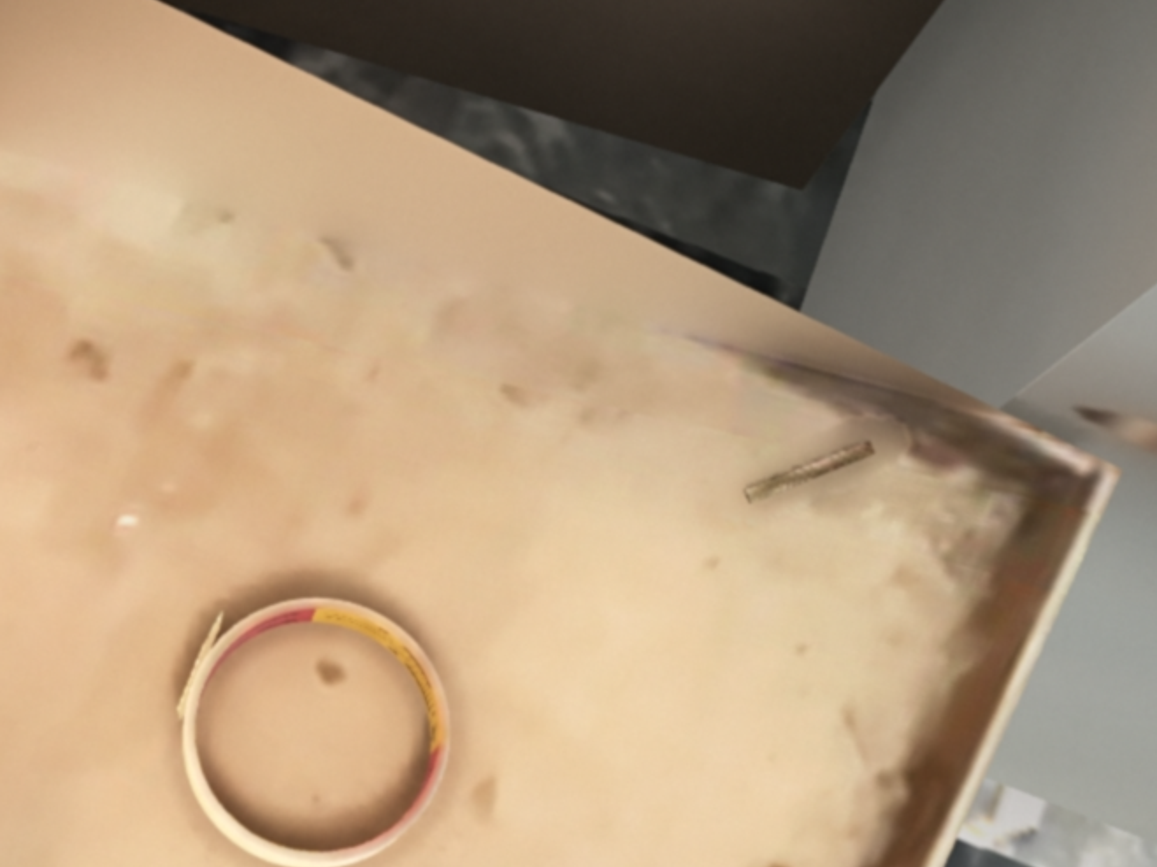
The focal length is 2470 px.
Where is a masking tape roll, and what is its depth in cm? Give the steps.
Position in the image: (394, 641)
Edges: (182, 754), (449, 712)
Span in pixels = √((449 - 182)² + (754 - 712)²) = 270 px
Physical span ≈ 8.7 cm
Distance from the camera = focal length · physical span / span in pixels = 2470 · 8.7 / 270 = 79.6 cm
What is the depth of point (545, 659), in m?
0.832
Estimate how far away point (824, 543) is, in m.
0.850
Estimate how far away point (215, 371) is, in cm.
84.2
